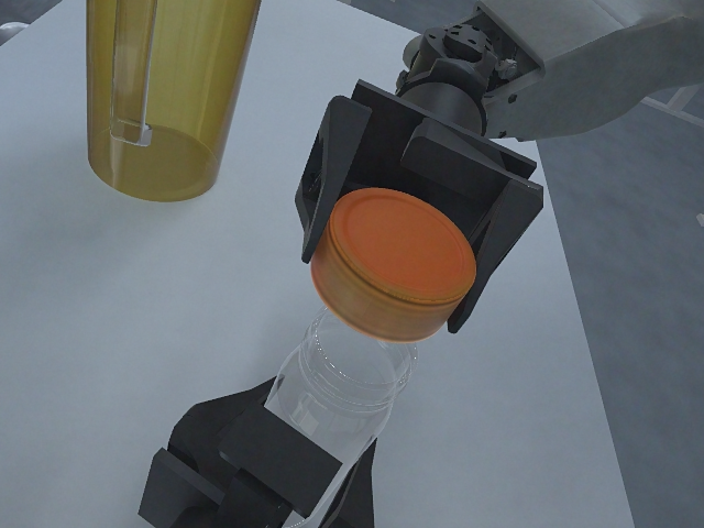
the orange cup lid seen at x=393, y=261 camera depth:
9in
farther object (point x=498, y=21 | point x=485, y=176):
point x=498, y=21
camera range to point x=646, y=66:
16in
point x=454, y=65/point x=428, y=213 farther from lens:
point x=454, y=65
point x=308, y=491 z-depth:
8in
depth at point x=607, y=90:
16in
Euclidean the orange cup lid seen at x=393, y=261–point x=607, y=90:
11in
